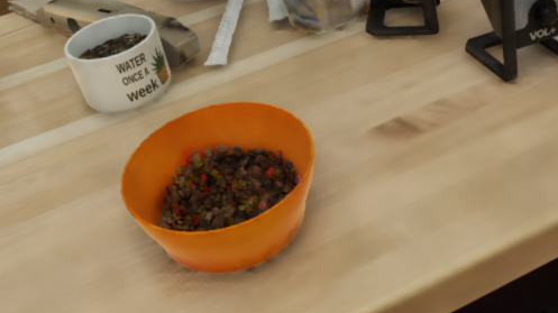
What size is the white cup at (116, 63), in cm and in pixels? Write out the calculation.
Real size ≈ 7.6 cm
Opposite edges: (76, 77), (162, 49)
Size in the image = √((162 - 76)² + (77 - 49)²) = 90 px
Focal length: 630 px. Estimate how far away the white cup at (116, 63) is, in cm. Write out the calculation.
Depth = focal length · real size / size in the image = 630 · 7.6 / 90 = 53.2 cm
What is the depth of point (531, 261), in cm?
37.1
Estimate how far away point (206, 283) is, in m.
0.365
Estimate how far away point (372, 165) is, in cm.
42.6
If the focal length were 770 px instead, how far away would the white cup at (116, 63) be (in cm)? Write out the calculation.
Depth = focal length · real size / size in the image = 770 · 7.6 / 90 = 65.0 cm
